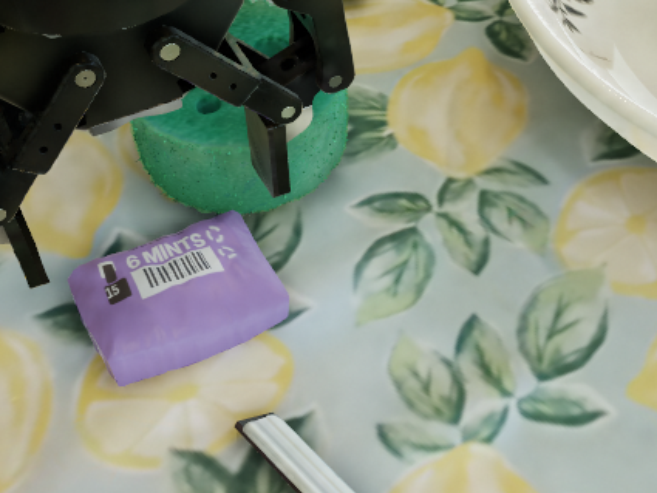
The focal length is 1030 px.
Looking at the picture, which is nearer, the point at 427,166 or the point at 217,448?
the point at 217,448

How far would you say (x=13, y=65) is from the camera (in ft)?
0.97

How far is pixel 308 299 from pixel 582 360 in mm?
110

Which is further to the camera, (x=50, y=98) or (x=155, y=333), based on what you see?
(x=155, y=333)

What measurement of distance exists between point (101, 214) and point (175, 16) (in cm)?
16.0

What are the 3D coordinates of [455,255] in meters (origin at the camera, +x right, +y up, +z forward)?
(0.053, -0.004, 0.426)

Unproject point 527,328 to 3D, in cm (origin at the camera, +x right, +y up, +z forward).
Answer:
(7.8, -3.2, 40.2)

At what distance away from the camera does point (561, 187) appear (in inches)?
17.70

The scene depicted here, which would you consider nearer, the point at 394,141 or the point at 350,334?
the point at 350,334

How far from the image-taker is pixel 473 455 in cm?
36.7

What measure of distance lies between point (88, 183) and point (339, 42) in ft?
0.55

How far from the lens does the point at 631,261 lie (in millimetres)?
422

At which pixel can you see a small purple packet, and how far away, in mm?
[180, 285], 401 mm

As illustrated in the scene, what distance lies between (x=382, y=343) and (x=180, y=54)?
146mm

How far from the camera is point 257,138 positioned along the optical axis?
37.5 cm

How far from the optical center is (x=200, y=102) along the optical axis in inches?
17.18

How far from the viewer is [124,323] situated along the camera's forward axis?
39.1 centimetres

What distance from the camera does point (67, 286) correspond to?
16.67 inches
